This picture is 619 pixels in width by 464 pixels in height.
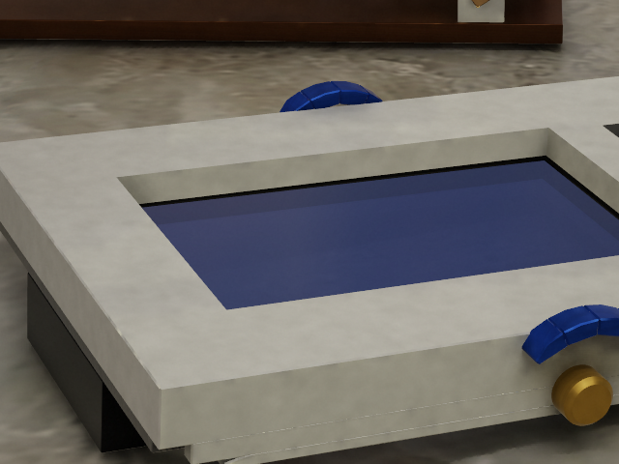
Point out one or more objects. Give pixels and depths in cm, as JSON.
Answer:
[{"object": "sash", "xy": [296, 357], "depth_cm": 40.1}]

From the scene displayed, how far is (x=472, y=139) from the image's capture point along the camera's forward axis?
0.498 metres

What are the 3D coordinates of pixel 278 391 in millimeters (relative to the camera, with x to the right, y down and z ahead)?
(-5, 27, 398)

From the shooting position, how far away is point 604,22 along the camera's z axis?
24.33 inches

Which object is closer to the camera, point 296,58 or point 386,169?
point 386,169

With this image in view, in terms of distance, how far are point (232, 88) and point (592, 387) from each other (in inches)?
7.54

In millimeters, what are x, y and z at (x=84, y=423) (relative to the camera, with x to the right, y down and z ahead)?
(-42, 36, 435)

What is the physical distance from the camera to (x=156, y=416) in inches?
15.45

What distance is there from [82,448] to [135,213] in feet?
0.161

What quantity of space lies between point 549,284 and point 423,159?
0.070 metres

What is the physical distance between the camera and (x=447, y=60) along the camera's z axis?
597mm

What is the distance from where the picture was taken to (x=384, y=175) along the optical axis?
494 millimetres

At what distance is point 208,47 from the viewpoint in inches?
23.96

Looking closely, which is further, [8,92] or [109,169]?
[8,92]

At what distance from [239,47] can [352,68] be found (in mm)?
33

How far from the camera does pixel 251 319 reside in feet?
1.356

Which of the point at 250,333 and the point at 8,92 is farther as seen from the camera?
the point at 8,92

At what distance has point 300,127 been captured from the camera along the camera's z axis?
49.7cm
